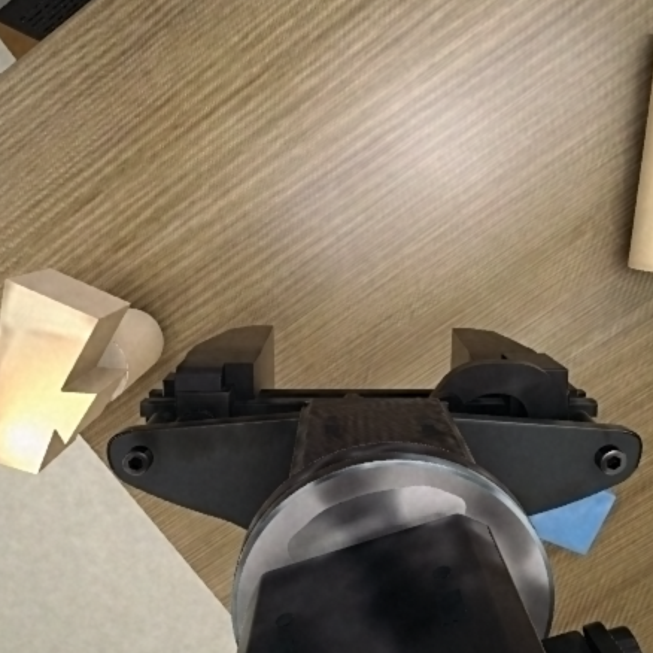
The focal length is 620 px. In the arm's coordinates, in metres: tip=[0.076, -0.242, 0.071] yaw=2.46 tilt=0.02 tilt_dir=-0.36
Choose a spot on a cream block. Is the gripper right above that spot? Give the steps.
Cream block: pixel (20, 431)
Going straight down, the gripper lands at: (357, 305)
Gap right in the picture ≈ -0.113 m
Gap up in the picture ≈ -0.030 m
Picture right, in the arm's axes = (cos(yaw), sin(yaw)) = (cos(2.46), sin(2.46)) = (-0.777, 0.630)
Picture up, in the arm's axes = (-sin(yaw), cos(yaw)) = (-0.630, -0.777)
Move = gap right × picture right + gap up × picture up = -0.113 × (-0.777, 0.630) + (-0.030) × (-0.630, -0.777) = (0.107, -0.048) m
Goal = tip + move = (0.076, -0.242) + (0.107, -0.048) = (0.183, -0.290) m
Distance to move = √(0.107² + (-0.048)²) = 0.117 m
Lined up (within 0.02 m)? 0.117 ≥ 0.02, so no
